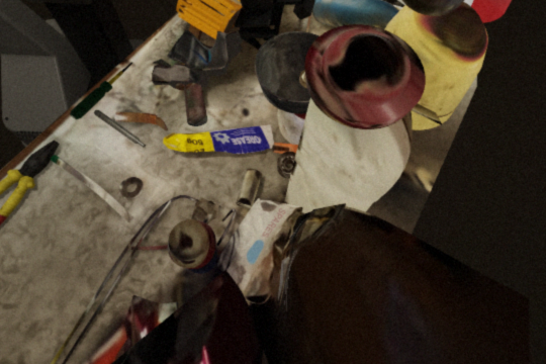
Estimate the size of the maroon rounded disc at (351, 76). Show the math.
Physical size ≈ 16.4 cm
Opposite edges: (305, 76), (425, 76)
Size in pixels = 425 - 305 = 120 px
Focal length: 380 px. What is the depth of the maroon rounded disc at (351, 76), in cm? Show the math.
Distance from the camera = focal length * physical size / size in pixels = 380 * 16.4 / 120 = 51.9 cm
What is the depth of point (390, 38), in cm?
51.9
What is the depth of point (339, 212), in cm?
55.3
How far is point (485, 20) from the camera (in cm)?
90.3
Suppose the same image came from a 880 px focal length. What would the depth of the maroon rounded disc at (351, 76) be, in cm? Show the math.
Distance from the camera = focal length * physical size / size in pixels = 880 * 16.4 / 120 = 120.3 cm
